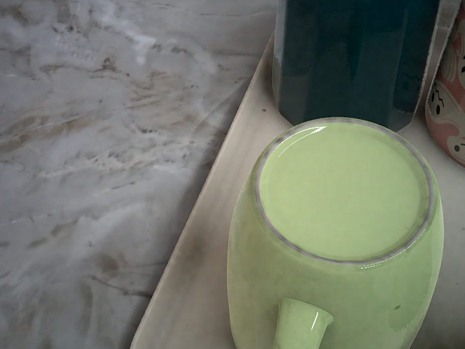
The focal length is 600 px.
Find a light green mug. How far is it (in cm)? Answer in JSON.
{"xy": [345, 234], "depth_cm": 18.1}
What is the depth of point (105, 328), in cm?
27.9
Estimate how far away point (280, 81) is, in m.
0.322
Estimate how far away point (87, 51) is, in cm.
38.4
